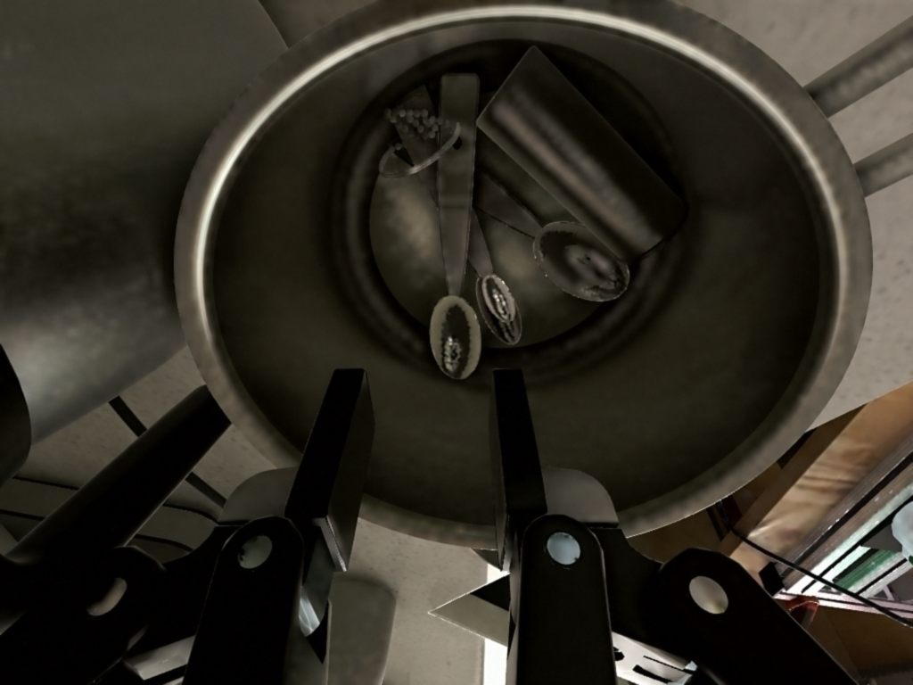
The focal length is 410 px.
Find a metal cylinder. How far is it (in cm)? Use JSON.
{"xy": [538, 93], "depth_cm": 13.5}
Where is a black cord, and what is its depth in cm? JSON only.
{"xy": [898, 618], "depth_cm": 46.7}
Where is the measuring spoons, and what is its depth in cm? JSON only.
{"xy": [430, 144], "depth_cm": 17.1}
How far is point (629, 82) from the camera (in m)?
0.14
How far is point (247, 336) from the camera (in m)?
0.14
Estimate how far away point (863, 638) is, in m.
1.25
